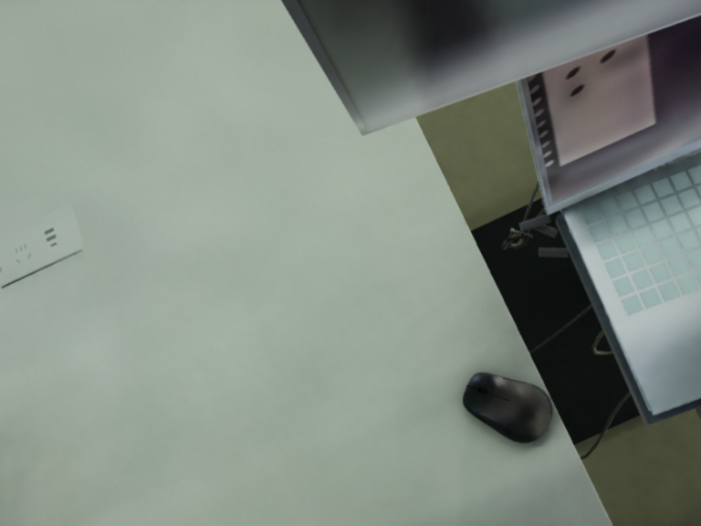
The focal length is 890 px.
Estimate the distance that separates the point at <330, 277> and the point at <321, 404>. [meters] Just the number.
0.150
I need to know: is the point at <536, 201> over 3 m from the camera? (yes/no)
no
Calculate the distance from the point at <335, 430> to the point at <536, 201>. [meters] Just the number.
0.912
